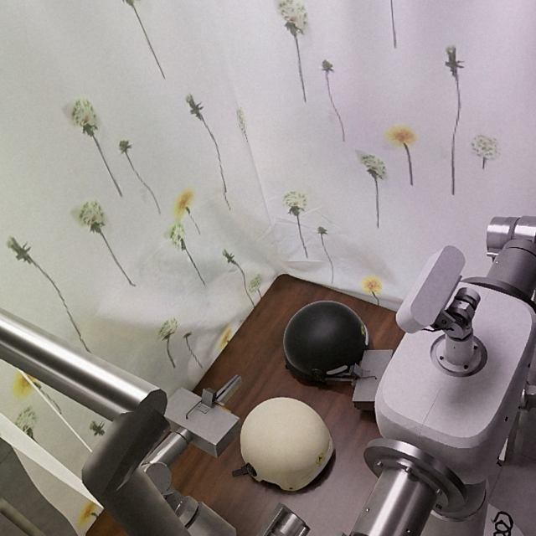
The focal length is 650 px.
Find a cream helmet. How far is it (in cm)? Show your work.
Position in the image: (271, 443)
Opposite edges: (276, 484), (297, 400)
Size in the image = sqrt((297 - 276)^2 + (484 - 400)^2) = 87 px
Real size ≈ 21.3 cm
Depth = focal length * real size / size in the image = 650 * 21.3 / 87 = 159.1 cm
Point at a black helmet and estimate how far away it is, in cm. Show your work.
Position in the image: (325, 331)
Opposite edges: (284, 341), (369, 341)
Size in the image = 369 - 284 = 85 px
Real size ≈ 24.1 cm
Depth = focal length * real size / size in the image = 650 * 24.1 / 85 = 184.3 cm
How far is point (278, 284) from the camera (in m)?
2.140
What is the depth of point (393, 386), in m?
1.060
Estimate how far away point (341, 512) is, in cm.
159.9
